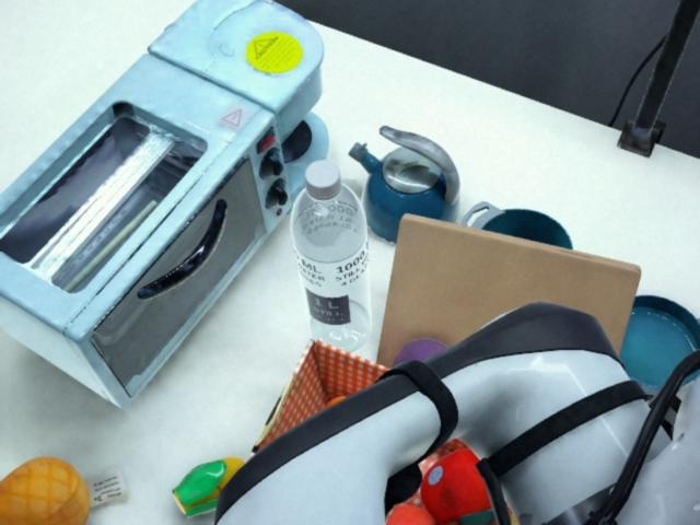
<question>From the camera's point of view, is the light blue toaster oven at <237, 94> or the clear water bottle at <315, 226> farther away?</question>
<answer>The light blue toaster oven</answer>
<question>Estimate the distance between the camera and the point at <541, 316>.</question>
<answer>461 mm</answer>
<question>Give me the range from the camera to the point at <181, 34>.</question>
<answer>952 mm</answer>
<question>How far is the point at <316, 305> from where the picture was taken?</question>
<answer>872 mm</answer>
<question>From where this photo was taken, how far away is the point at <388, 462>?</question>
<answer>375 mm</answer>
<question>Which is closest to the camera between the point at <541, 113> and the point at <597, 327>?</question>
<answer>The point at <597, 327></answer>
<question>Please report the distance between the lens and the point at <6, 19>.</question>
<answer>1290 mm</answer>
